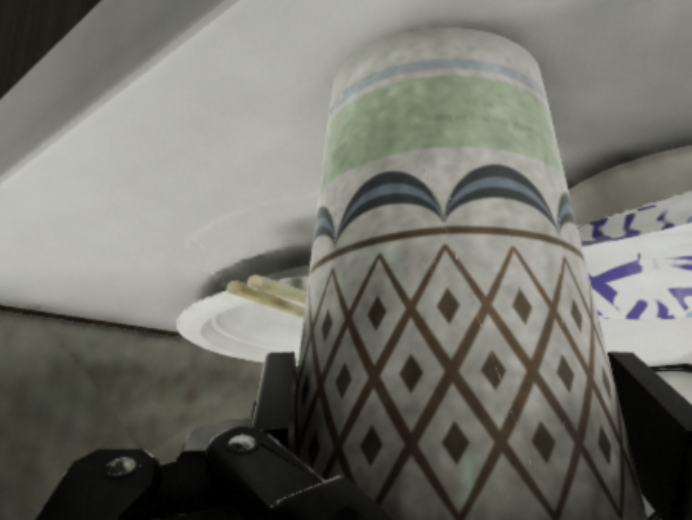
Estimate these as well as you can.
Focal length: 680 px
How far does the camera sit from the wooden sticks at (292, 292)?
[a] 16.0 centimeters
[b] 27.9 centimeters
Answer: b
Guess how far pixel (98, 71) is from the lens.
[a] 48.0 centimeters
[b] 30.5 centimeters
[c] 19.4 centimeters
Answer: c
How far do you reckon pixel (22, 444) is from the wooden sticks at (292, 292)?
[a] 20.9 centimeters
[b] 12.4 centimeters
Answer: a
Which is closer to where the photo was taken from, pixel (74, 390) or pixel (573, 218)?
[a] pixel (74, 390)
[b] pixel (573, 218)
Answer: b
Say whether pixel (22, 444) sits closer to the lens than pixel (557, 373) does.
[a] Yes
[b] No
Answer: b
